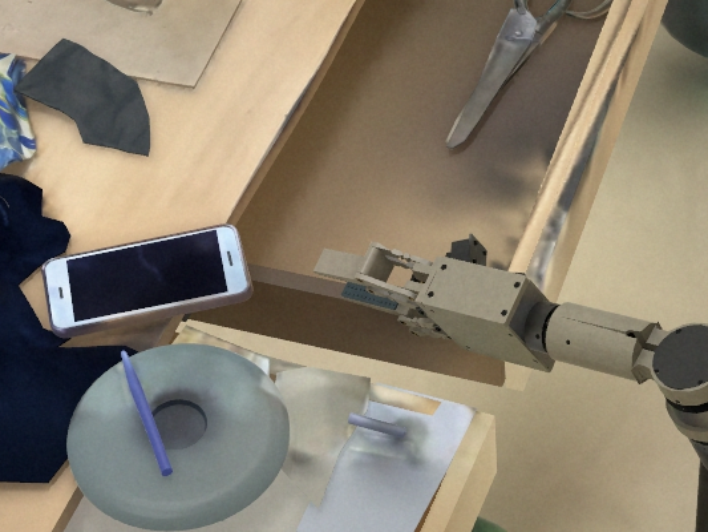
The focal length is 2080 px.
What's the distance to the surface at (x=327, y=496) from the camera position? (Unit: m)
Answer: 1.57
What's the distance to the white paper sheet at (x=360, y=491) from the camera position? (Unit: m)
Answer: 1.57
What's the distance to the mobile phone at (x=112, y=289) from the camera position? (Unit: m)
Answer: 1.68
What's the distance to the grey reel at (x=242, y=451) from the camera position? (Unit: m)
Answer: 1.56
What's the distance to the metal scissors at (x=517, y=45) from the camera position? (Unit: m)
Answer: 1.96
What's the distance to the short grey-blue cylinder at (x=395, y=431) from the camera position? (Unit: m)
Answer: 1.60
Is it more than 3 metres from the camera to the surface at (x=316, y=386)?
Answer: No.
